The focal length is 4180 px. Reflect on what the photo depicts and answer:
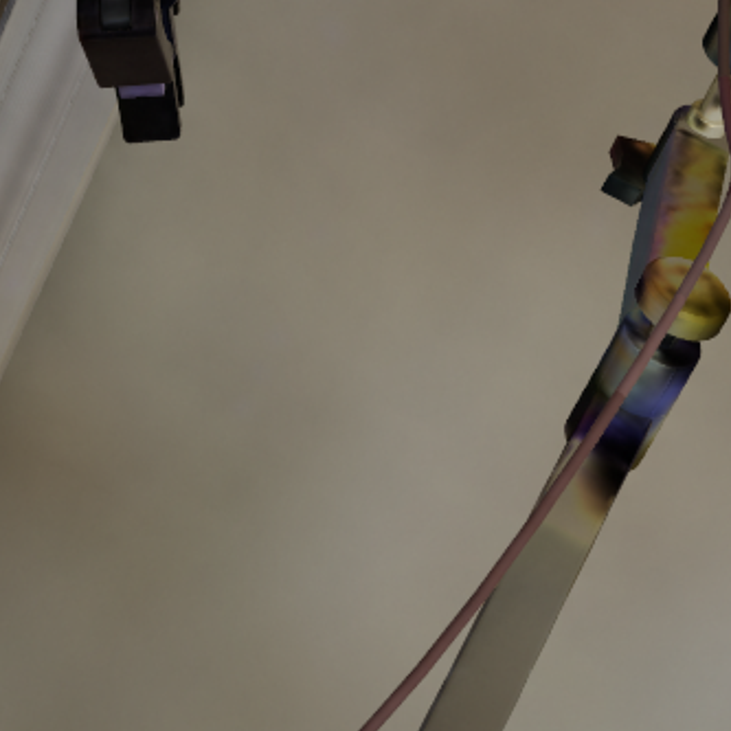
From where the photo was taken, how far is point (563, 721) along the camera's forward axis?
2.04 m

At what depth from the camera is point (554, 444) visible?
196.5 cm

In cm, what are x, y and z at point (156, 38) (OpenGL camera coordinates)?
(-7.1, 11.2, -143.2)

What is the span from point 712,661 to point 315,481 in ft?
0.69

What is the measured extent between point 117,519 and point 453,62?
1.097 ft

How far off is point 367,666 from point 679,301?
0.88 m

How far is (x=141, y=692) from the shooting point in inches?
83.98

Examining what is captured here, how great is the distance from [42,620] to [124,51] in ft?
2.41

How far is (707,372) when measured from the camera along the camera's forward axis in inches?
75.38

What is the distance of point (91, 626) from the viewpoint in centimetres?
212.4

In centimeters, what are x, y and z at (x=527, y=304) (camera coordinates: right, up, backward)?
(7.5, 2.8, -193.3)

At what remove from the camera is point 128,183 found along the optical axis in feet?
6.50

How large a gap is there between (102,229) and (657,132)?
294 millimetres

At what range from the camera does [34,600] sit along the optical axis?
2.13 m

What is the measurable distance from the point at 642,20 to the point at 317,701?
0.43 metres

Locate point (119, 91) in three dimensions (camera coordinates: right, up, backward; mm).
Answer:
(-88, 98, -1496)

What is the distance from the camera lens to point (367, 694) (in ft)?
6.82

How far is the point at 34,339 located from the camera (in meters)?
2.05
